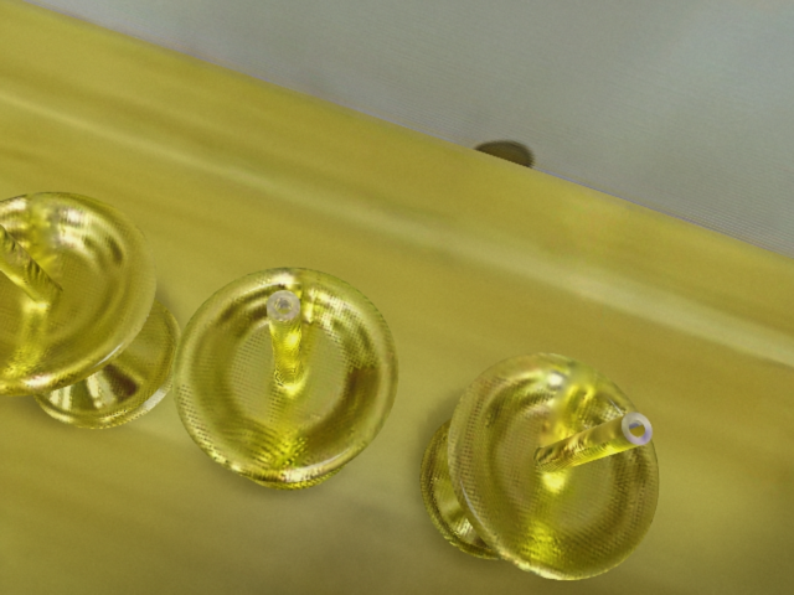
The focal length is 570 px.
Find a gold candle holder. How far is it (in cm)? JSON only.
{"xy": [278, 361], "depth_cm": 17.2}
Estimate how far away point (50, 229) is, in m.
0.201
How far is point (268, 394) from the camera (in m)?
0.191
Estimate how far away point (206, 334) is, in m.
0.189
